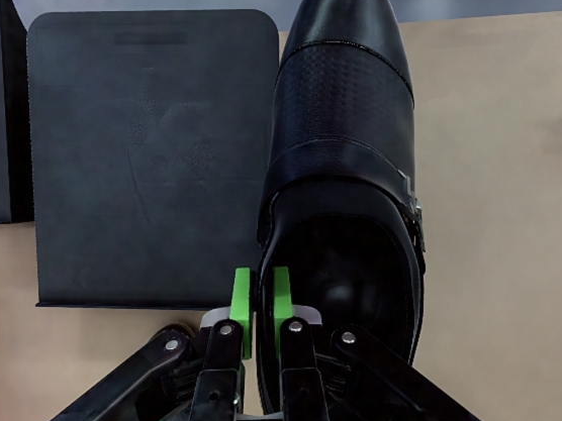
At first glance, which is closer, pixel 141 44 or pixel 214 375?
pixel 214 375

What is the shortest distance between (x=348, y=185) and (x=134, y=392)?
9.9 centimetres

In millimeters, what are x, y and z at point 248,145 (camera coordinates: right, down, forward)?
(-28, -54, 266)

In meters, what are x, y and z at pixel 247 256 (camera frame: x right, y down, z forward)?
(-0.029, 0.040, 0.273)

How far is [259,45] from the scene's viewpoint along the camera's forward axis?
0.261 meters

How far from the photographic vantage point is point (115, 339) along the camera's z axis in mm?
331

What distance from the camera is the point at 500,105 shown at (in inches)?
14.69

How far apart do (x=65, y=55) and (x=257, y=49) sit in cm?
16.2

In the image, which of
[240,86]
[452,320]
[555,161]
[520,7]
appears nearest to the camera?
[240,86]

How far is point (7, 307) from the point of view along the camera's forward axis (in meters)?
0.340

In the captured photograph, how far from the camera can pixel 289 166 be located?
0.438 feet

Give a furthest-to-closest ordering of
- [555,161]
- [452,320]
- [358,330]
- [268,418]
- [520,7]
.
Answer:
[520,7]
[555,161]
[452,320]
[358,330]
[268,418]

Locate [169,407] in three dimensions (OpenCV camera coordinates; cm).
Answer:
(-4.0, 7.0, 11.2)

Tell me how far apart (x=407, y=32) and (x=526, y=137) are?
0.185m

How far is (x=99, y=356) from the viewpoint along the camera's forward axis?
32.7 cm

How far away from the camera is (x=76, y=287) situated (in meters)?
0.278

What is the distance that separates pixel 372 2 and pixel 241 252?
0.199m

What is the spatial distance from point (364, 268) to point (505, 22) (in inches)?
15.96

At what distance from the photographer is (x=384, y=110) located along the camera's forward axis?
165 millimetres

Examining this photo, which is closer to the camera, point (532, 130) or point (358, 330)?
point (358, 330)

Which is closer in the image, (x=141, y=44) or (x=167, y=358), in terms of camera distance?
(x=167, y=358)

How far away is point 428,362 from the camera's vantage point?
0.319 meters

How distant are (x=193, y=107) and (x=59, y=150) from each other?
12.3 centimetres
